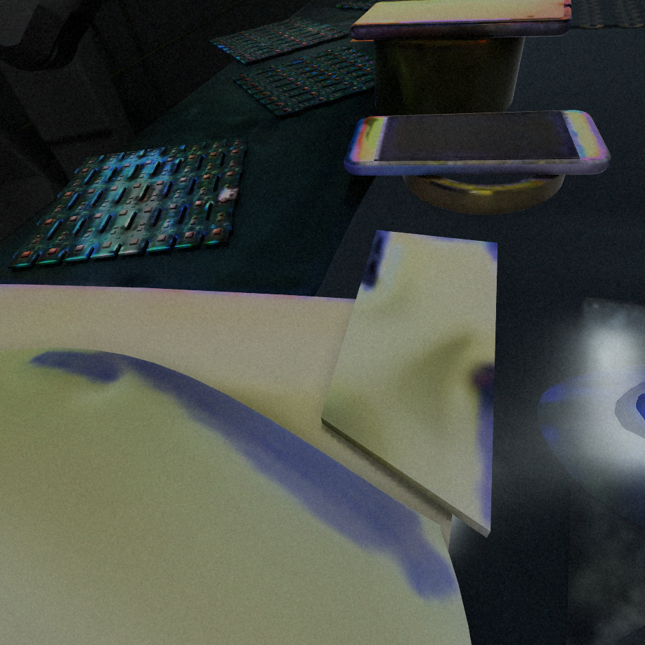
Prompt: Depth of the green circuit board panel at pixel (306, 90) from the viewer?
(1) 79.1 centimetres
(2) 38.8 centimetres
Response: 2

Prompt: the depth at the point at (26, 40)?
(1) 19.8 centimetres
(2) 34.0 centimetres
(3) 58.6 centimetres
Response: 3

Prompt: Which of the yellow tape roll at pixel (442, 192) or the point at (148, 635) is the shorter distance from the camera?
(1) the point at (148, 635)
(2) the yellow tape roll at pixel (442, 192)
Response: 1

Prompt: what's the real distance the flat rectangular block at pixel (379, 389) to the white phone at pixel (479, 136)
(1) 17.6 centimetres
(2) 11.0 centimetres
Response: 1

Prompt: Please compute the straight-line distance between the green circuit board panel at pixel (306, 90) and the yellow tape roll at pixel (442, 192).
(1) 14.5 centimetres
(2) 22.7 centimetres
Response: 2

